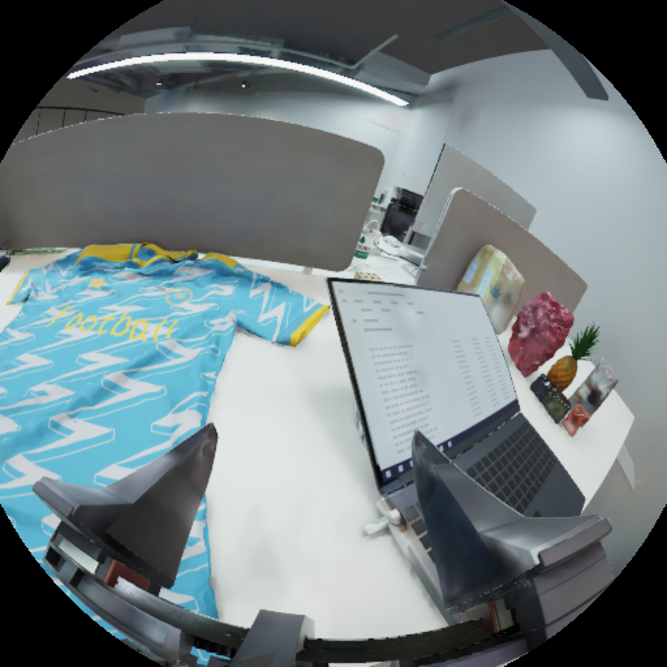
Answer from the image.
pixel (x=332, y=218) range from camera: 55.0 cm
depth at the dark snack bag at pixel (x=554, y=404): 41.8 cm
Distance (the bumpy red block at pixel (x=533, y=336), the pineapple at pixel (x=567, y=369)): 12.8 cm
the pineapple at pixel (x=567, y=369) range from camera: 44.7 cm
